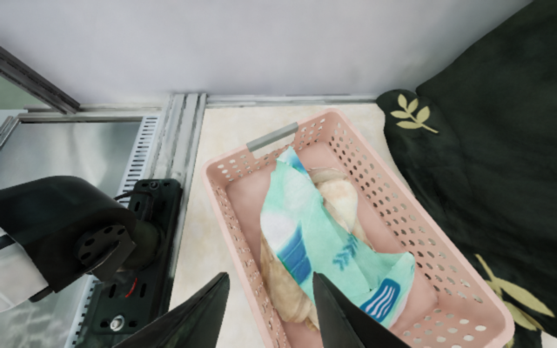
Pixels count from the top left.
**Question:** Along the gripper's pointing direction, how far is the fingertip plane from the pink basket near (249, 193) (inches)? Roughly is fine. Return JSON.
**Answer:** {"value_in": 7}

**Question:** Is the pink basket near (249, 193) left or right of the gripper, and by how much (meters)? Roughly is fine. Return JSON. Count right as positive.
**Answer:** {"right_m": -0.04}

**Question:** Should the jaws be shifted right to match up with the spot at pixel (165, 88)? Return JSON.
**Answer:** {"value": false}

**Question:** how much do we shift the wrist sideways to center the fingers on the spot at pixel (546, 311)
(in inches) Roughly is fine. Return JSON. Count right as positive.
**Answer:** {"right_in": 11}

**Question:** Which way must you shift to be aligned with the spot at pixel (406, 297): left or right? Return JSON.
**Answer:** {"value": "right"}

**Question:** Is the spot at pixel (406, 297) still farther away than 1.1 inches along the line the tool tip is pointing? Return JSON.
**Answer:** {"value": true}

